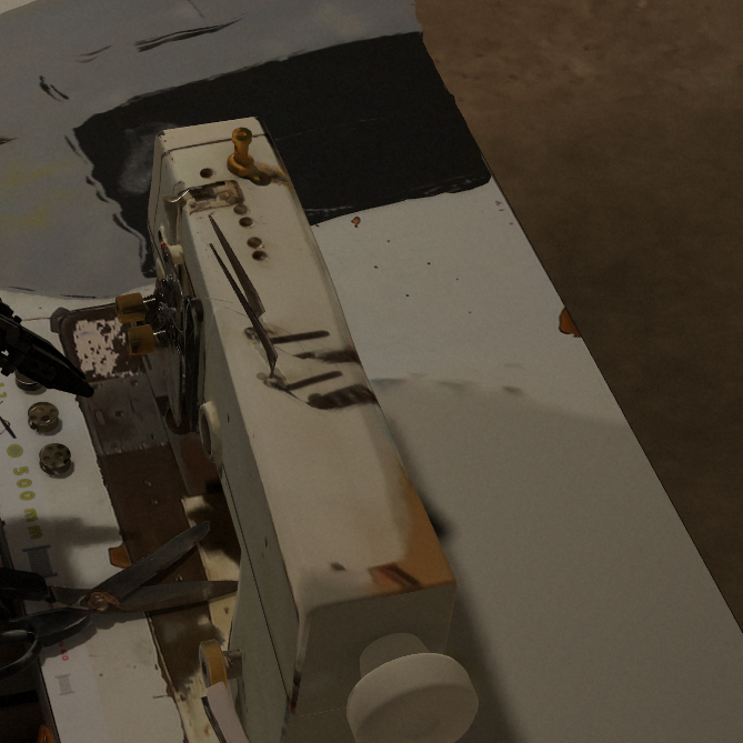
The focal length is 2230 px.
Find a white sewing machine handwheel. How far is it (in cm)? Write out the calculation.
Location: (397, 666)
Opposite edges: (353, 688), (473, 688)
Size in pixels = 473 - 353 = 120 px
Real size ≈ 7.1 cm
Distance = focal length × real size / size in pixels = 2230 × 7.1 / 120 = 131.9 cm
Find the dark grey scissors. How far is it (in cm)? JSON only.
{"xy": [117, 598], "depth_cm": 161.1}
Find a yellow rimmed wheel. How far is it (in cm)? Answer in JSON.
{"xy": [213, 672], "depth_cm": 150.8}
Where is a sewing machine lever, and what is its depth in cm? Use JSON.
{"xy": [220, 713], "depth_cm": 146.4}
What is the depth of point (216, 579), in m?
1.64
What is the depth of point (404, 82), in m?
2.05
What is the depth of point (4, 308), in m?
1.59
